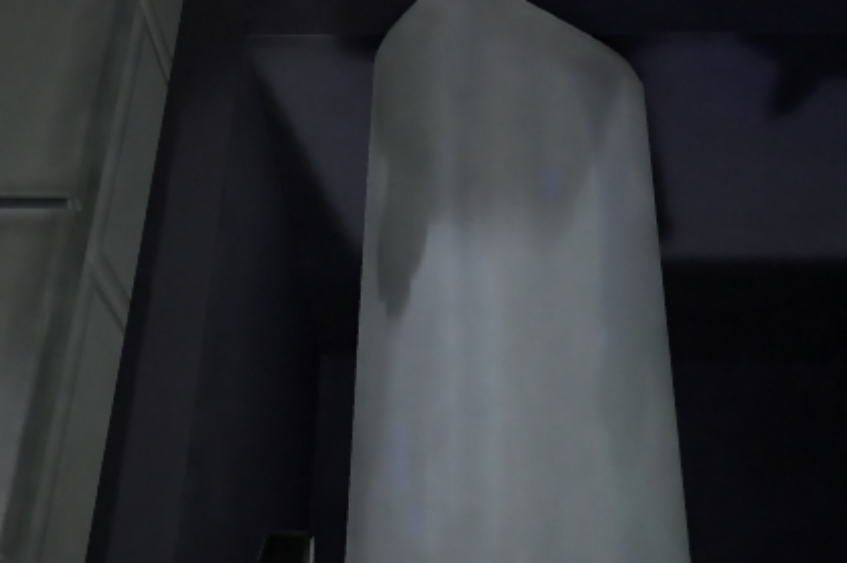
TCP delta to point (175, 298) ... left by 0.083m, up by 0.025m, forward by 0.079m
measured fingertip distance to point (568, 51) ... 0.140m
